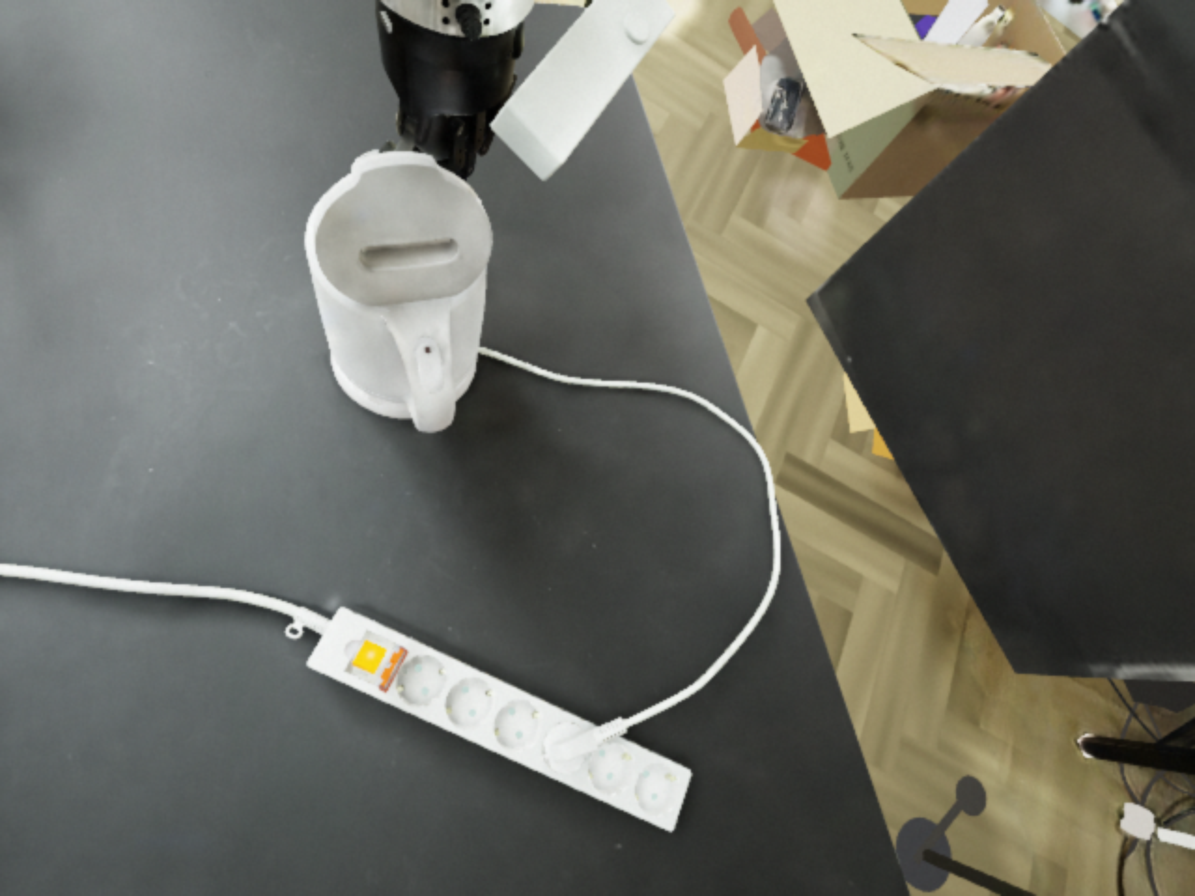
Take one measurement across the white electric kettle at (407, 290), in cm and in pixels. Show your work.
Actual size ≈ 12.0 cm
Edge pixels: (312, 278), (485, 300)
Size in the image = sqrt((485 - 312)^2 + (300 - 278)^2) = 174 px
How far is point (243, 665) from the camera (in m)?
0.481
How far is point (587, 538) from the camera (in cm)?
58.5
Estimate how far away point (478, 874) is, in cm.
47.9
